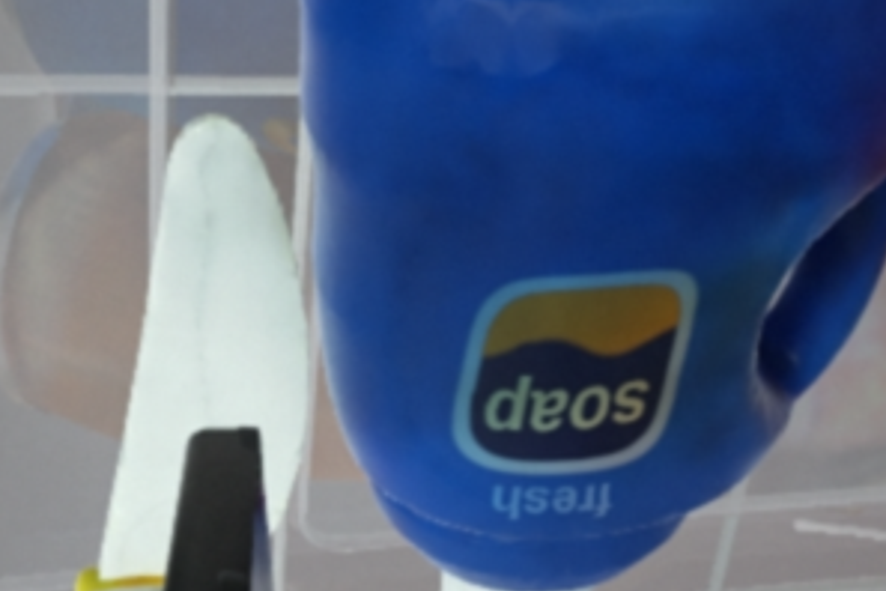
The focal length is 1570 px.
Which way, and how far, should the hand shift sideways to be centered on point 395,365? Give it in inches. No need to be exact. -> 1 inch to the left
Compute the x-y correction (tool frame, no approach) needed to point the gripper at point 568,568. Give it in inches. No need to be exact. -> 0 inches to the left, 1 inch down
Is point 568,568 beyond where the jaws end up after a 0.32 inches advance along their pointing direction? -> yes
